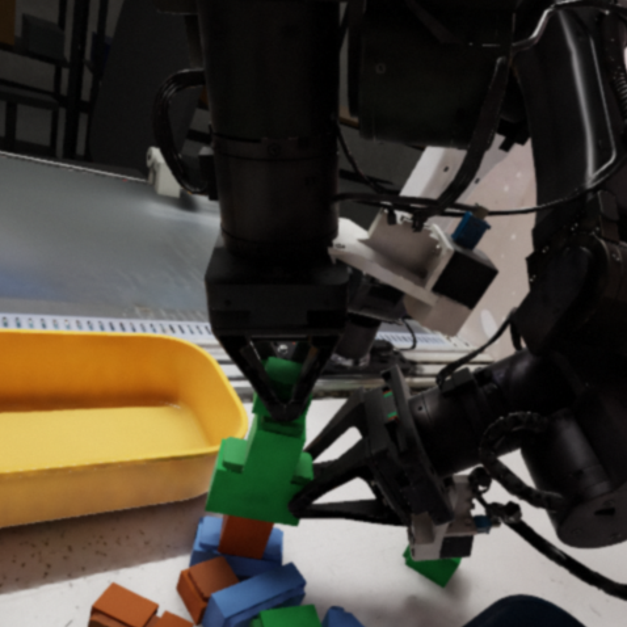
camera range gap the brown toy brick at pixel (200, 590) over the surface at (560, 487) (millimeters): 79
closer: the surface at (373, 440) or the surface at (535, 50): surface at (373, 440)
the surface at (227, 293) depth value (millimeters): 253
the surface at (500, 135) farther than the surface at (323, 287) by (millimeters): 228
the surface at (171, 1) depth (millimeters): 248
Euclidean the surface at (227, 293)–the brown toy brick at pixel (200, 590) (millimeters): 211
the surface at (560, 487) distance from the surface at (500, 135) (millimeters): 323
